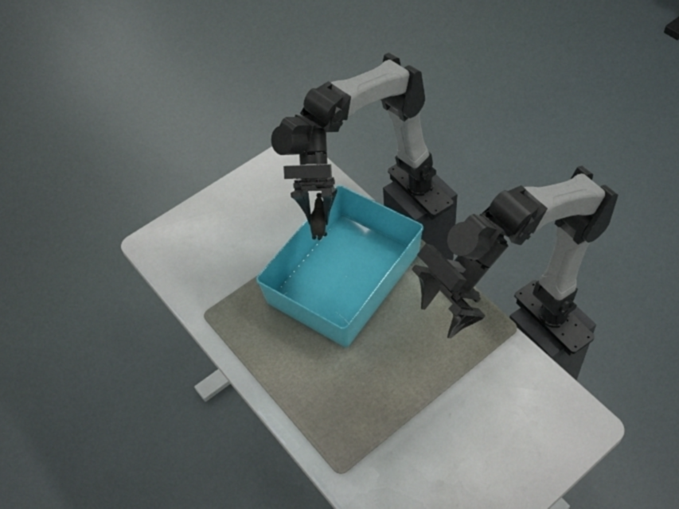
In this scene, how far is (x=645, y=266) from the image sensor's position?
2.640 m

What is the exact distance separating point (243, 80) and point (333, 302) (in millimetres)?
1767

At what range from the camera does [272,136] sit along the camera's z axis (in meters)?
1.581

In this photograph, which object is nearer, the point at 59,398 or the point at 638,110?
the point at 59,398

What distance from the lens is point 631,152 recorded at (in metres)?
2.932

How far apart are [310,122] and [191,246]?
0.513 m

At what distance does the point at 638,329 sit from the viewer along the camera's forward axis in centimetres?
250.7

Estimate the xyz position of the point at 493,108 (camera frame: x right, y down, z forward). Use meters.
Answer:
(0.599, -0.567, 3.115)

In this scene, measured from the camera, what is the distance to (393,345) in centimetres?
172.4

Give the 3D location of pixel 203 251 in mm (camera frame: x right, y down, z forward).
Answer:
(-322, -7, 1916)

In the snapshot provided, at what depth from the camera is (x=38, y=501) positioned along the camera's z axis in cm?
233.9

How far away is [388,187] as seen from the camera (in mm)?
2141

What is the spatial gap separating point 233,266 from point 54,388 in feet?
3.310

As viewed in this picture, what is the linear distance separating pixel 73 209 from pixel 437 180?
1.491 m

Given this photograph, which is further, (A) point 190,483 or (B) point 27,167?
(B) point 27,167

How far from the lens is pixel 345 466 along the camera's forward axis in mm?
1577

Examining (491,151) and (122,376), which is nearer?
(122,376)
